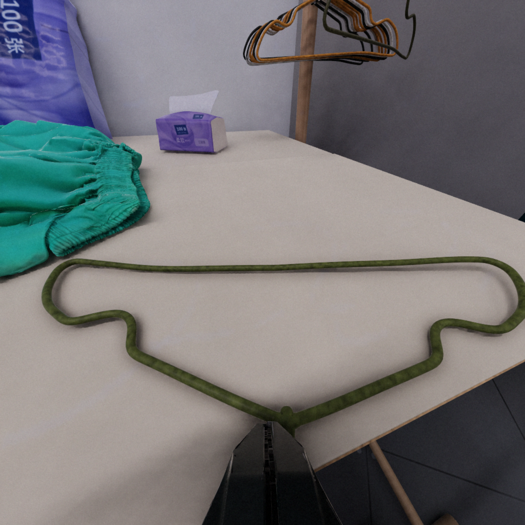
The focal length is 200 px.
Relative to the end effector, the olive green hanger at pixel (315, 412) falls on the right.
Centering the tool tip on point (36, 428) calls for a sideways translation of 8.5 cm to the left.
Between point (169, 192) and point (378, 345), the end-of-arm tool is nearest to point (378, 345).
To be level with the olive green hanger at pixel (315, 412), the gripper must still advance 0.6 cm.
In the pointing direction, the distance still to close between the jaws and point (36, 428) is 0.7 cm.
